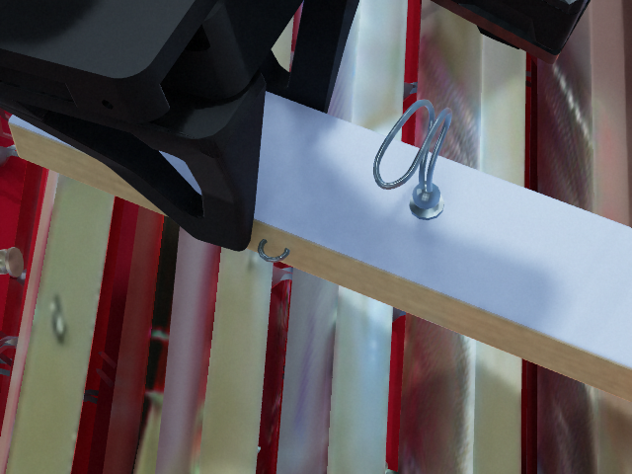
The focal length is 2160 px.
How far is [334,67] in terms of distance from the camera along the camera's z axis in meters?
0.493

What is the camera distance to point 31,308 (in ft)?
1.916

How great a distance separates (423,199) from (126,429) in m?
0.158

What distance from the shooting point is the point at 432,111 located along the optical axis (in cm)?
47.2

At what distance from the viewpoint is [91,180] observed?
20.22 inches

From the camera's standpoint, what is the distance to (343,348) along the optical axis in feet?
1.812

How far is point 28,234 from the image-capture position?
0.764 m

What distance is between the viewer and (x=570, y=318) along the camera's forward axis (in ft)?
1.543

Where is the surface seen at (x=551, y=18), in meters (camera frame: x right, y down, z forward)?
(0.042, -0.039, 0.385)

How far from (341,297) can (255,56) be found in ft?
0.467

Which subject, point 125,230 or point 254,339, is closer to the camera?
point 254,339

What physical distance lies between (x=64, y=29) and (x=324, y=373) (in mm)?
169

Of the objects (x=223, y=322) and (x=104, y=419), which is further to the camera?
(x=104, y=419)

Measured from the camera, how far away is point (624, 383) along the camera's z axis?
46.9 centimetres

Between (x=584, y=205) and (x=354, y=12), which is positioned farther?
(x=584, y=205)

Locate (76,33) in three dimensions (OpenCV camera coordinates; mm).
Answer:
(-45, -39, 408)

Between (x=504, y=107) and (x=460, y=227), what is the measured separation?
11.9 centimetres
